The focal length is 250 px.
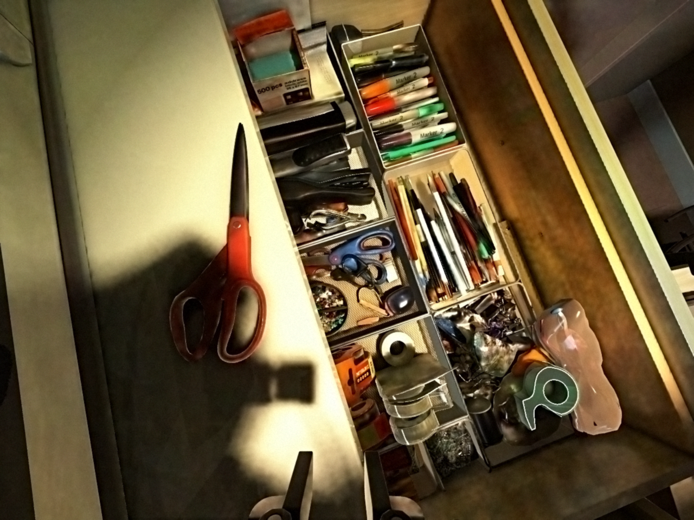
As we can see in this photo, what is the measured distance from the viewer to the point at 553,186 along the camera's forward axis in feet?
1.12

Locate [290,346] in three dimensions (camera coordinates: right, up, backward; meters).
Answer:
(-0.047, -0.073, -0.213)

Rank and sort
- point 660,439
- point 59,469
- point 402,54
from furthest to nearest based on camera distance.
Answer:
point 402,54
point 660,439
point 59,469

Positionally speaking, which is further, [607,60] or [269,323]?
[607,60]

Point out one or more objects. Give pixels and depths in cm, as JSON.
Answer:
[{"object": "blue scissors", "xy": [349, 248], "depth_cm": 40.0}, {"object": "red scissors", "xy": [235, 260], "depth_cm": 20.9}]

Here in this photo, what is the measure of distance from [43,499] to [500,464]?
46.2 centimetres

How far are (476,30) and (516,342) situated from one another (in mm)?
472

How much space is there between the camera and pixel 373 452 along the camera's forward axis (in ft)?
0.41

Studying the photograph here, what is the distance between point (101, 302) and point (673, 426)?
0.61m

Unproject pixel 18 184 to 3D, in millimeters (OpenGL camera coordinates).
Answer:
(-223, 51, -171)

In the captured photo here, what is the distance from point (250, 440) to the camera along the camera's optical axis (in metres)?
0.20

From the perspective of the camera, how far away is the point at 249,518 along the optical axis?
0.300ft

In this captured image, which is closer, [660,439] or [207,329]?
[207,329]

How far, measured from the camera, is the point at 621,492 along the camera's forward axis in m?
0.27

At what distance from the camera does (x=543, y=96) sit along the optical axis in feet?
1.07

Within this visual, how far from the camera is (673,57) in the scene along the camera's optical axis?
1092 millimetres

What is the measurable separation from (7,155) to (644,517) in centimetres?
68.7

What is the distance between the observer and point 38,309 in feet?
0.54
